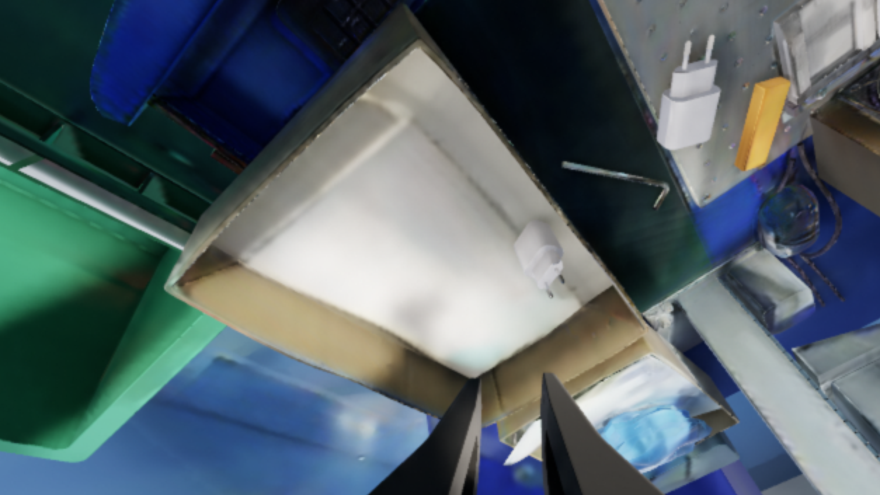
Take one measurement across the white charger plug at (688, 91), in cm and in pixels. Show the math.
Actual size ~ 3.8 cm
Opposite edges: (670, 88), (718, 98)
Apparent size = sqrt((718 - 670)**2 + (98 - 88)**2) = 49 px
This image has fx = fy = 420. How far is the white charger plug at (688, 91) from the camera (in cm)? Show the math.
Distance = focal length * actual size / apparent size = 420 * 3.8 / 49 = 32.6 cm
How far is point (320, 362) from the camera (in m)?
0.37
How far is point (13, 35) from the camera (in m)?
0.38
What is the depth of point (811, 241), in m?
0.50
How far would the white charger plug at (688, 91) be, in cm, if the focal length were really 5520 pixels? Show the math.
Distance = focal length * actual size / apparent size = 5520 * 3.8 / 49 = 428.1 cm
